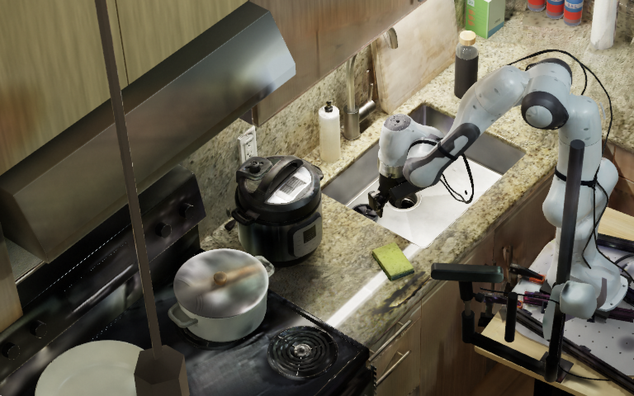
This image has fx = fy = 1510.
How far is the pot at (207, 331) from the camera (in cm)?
398.7
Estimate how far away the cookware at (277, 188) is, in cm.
405.7
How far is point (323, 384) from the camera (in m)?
3.807
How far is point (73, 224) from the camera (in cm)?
308.6
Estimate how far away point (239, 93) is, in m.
3.364
